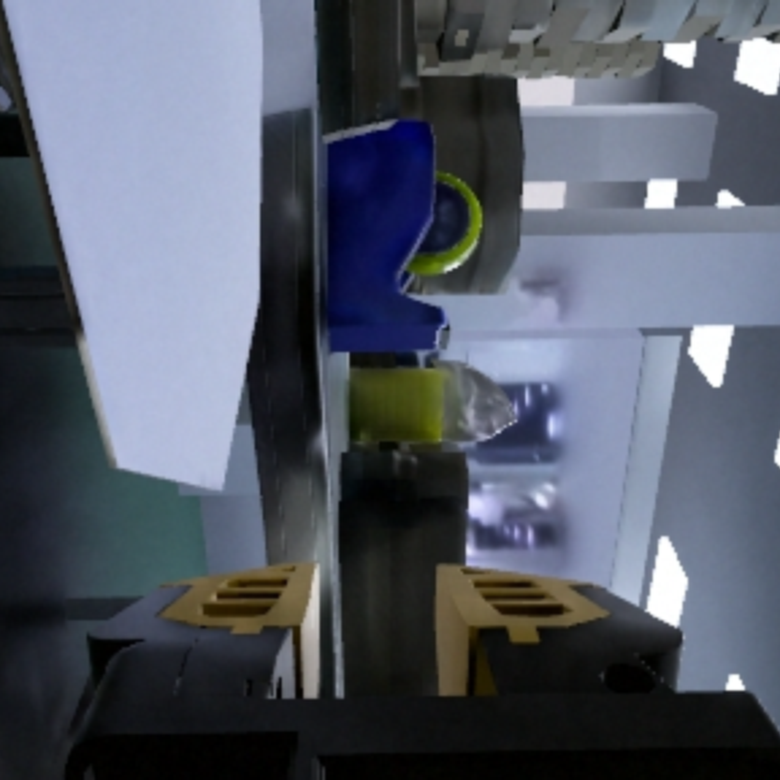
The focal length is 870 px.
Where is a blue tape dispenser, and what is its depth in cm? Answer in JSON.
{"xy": [437, 218], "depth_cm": 78.5}
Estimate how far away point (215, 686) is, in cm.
9.1
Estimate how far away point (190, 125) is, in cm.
29.5
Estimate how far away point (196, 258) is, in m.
0.302
